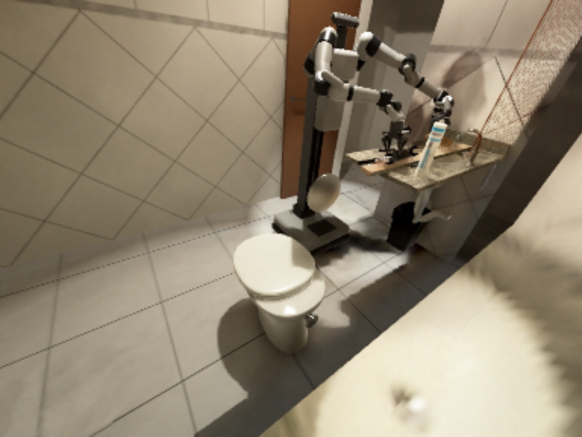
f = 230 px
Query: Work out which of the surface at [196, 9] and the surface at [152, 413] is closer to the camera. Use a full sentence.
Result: Between the surface at [196, 9] and the surface at [152, 413], the lens is nearest to the surface at [152, 413].
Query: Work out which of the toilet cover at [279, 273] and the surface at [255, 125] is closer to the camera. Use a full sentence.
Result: Between the toilet cover at [279, 273] and the surface at [255, 125], the lens is nearest to the toilet cover at [279, 273].
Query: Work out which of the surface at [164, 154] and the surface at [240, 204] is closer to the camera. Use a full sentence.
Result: Between the surface at [164, 154] and the surface at [240, 204], the lens is nearest to the surface at [164, 154].
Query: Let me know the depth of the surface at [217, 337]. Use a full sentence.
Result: Looking through the camera, the surface at [217, 337] is about 4.2 ft away.
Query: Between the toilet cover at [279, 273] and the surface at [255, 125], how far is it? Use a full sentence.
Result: The distance separating the surface at [255, 125] and the toilet cover at [279, 273] is roughly 4.7 ft.
